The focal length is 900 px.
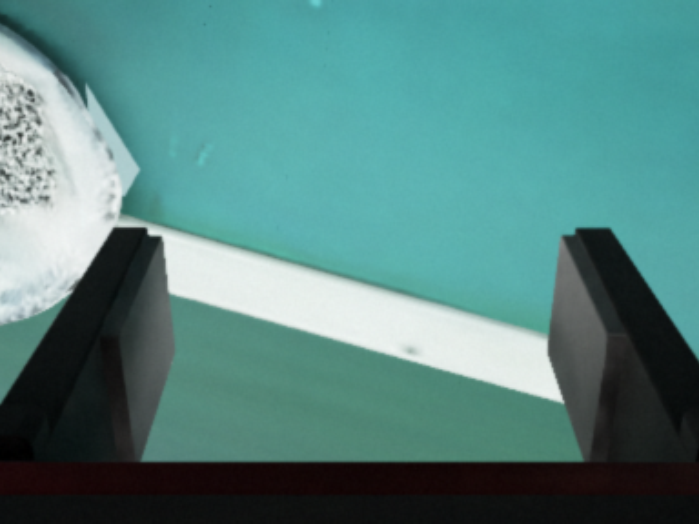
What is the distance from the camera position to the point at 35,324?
16.91 inches

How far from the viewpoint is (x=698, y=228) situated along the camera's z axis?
0.33 metres

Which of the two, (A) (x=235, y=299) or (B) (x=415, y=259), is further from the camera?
(A) (x=235, y=299)

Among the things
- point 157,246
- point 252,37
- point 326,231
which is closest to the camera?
point 157,246

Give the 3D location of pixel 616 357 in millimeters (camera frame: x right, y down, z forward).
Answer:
(41, 15, 140)

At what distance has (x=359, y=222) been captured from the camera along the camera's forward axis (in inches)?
13.83

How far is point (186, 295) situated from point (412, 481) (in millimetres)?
300

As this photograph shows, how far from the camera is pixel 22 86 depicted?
323 millimetres

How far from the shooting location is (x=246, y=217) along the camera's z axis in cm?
35.9

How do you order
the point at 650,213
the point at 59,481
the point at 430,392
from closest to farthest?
the point at 59,481 < the point at 650,213 < the point at 430,392

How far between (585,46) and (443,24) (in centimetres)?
4.6

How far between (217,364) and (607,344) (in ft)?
1.01

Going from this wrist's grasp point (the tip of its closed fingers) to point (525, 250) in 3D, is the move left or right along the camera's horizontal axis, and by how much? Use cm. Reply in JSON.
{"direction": "right", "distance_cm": 6.5}

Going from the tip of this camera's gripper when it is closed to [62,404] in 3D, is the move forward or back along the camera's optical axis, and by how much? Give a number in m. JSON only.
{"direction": "back", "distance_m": 0.055}

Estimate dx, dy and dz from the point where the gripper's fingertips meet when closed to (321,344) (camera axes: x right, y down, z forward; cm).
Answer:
(-1.5, 3.1, 23.1)

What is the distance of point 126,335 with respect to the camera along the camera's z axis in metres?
0.14

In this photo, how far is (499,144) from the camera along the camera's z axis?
1.044 feet

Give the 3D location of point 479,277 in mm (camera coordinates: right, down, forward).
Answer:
(52, 6, 360)

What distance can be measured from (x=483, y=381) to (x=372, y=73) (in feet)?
0.53

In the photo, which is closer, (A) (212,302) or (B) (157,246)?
(B) (157,246)

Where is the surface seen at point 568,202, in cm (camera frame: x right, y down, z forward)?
(8.0, -2.2, 33.0)

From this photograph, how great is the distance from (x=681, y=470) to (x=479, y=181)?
237 millimetres

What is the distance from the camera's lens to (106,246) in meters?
0.16

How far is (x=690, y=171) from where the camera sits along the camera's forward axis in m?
0.31

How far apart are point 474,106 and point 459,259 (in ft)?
0.23

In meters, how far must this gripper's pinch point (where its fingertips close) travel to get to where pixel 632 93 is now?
0.16

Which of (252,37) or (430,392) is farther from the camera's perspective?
(430,392)
